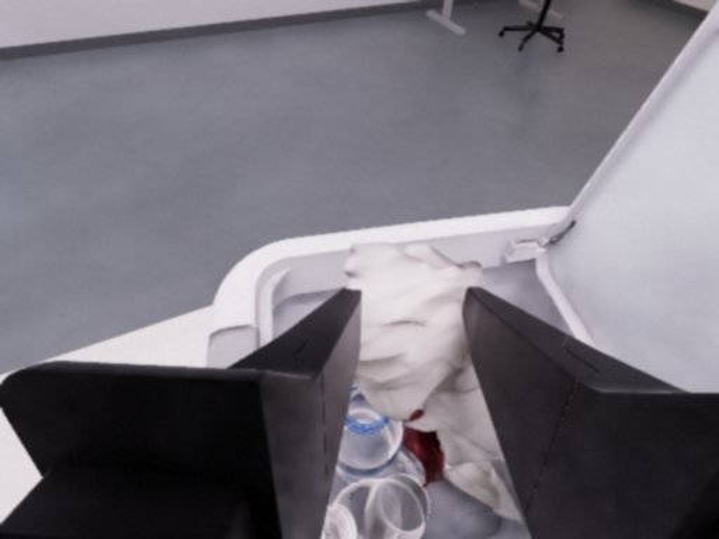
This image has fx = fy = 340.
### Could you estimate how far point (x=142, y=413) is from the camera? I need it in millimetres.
36 millimeters

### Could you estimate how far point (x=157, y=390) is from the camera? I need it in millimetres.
34 millimeters

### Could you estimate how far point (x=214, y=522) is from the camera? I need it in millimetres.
35 millimeters

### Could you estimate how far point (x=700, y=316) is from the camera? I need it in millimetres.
142 millimeters

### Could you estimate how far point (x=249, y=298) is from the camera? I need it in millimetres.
172 millimeters

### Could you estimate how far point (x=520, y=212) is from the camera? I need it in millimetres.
215 millimeters

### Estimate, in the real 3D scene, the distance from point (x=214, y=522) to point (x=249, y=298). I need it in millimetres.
143 millimeters

